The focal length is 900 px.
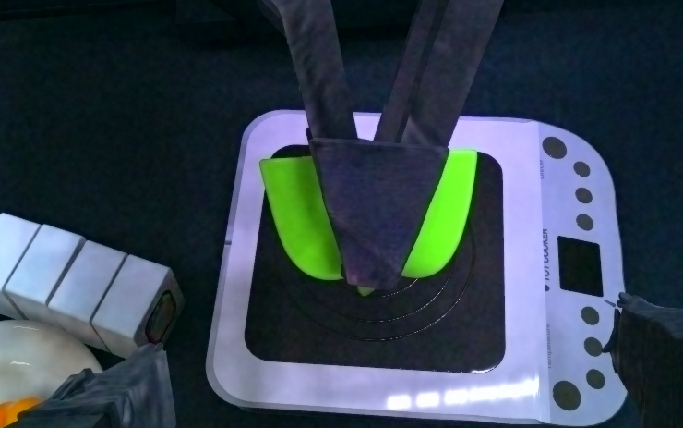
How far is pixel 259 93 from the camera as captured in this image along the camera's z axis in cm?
50.3

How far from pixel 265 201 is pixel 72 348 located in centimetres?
11.2

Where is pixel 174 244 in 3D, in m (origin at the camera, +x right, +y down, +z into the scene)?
(-0.084, 0.015, 0.456)

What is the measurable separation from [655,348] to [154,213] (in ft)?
1.20

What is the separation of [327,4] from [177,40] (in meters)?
0.38

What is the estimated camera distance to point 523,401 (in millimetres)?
372

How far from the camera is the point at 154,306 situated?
0.40 meters

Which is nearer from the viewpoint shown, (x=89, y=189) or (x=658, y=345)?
(x=658, y=345)

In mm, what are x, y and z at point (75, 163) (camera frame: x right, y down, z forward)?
(-143, -27, 485)

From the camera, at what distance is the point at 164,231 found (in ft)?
1.51

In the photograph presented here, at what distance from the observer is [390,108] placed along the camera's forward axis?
23.2cm

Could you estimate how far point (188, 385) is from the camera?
0.42m

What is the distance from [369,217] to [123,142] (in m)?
0.34

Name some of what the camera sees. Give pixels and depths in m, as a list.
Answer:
- white segmented block (145, 306): 0.397 m

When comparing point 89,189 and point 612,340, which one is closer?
point 612,340

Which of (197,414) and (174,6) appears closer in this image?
(197,414)

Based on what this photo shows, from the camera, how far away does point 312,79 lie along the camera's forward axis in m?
0.17

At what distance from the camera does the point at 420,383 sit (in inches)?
14.87
